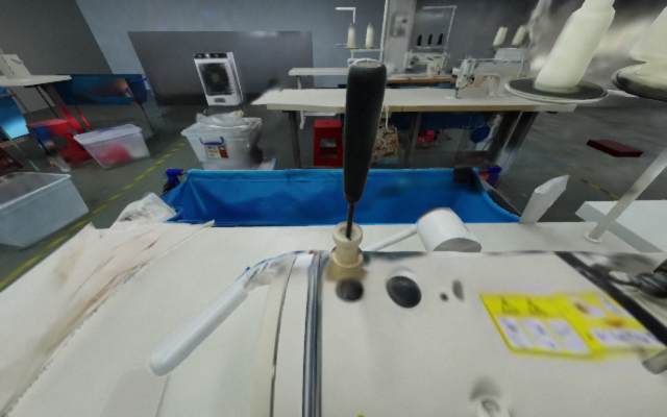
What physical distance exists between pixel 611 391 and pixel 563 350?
0.017m

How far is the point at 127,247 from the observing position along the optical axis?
1.433ft

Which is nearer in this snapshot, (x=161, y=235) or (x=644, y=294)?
(x=644, y=294)

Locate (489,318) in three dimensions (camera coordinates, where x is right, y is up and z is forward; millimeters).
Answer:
(76, -54, 109)

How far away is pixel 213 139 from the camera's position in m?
1.484

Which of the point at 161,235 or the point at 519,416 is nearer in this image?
the point at 519,416

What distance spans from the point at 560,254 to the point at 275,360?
18.8cm

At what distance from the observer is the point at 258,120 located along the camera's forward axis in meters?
1.688

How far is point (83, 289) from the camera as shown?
1.181ft

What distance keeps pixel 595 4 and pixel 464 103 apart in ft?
4.470

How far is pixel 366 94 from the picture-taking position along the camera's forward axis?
5.9 centimetres

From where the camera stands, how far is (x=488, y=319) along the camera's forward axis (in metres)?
0.108

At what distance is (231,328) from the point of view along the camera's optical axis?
33.6 centimetres

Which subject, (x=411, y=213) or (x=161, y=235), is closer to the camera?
(x=161, y=235)

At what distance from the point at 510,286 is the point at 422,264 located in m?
0.050

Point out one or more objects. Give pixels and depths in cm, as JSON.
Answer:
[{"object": "box", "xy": [227, 151], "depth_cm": 154.2}, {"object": "cream thread cone", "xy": [576, 59], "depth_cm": 29.6}, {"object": "black handled screwdriver", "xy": [365, 132], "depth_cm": 6.7}, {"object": "thread stand", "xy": [584, 89], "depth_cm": 31.1}]

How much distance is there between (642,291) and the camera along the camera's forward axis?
12.4cm

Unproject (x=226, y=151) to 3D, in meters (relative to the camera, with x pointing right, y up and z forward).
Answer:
(-0.743, 0.395, 1.542)
